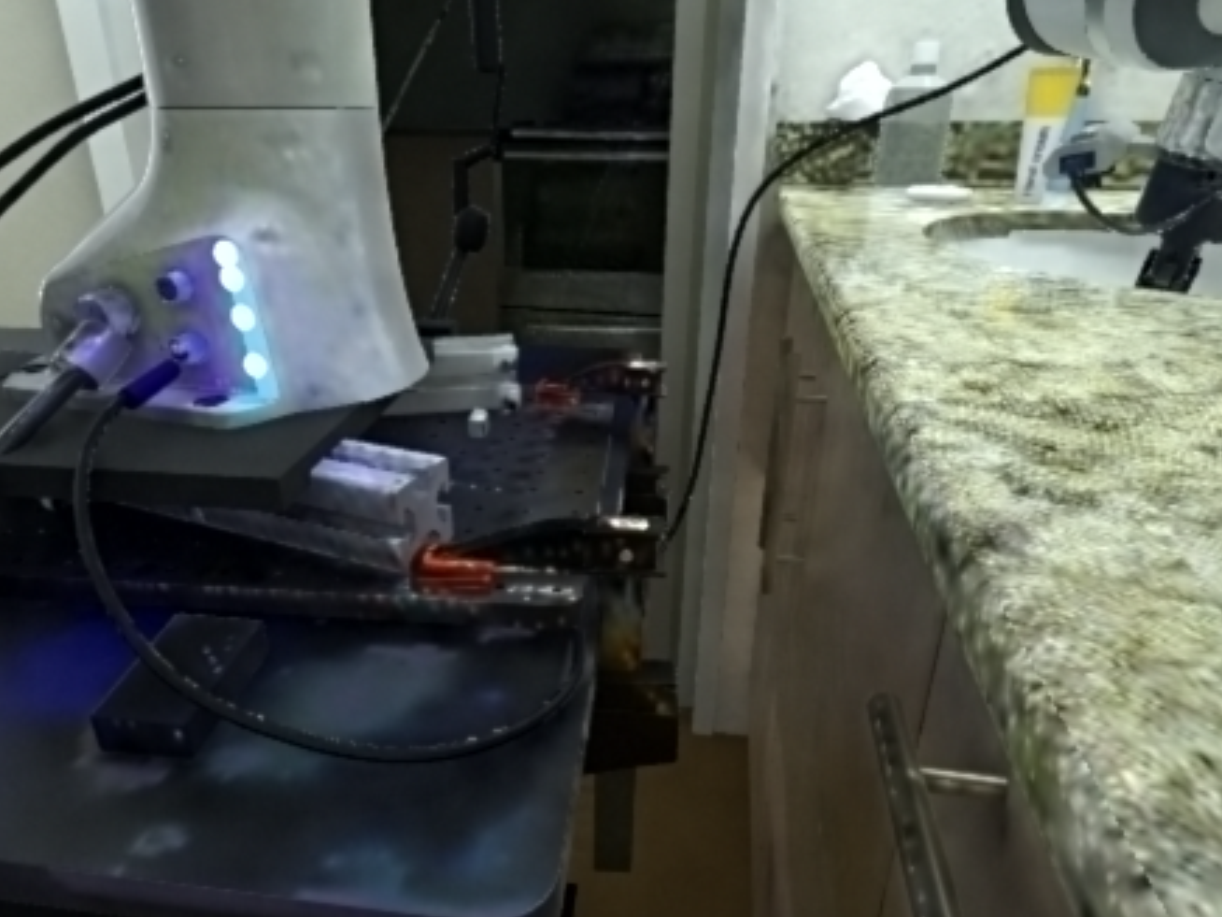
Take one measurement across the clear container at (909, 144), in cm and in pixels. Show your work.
Actual size: about 7.6 cm
Edge pixels: (880, 136), (946, 145)
Apparent size = sqrt((946 - 880)^2 + (145 - 136)^2) = 67 px
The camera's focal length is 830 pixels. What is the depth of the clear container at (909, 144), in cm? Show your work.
Distance = focal length * actual size / apparent size = 830 * 7.6 / 67 = 94.1 cm
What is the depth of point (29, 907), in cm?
90.4
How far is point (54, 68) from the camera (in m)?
1.163
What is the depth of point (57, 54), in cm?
115.4
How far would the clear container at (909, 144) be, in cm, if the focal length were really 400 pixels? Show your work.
Distance = focal length * actual size / apparent size = 400 * 7.6 / 67 = 45.4 cm
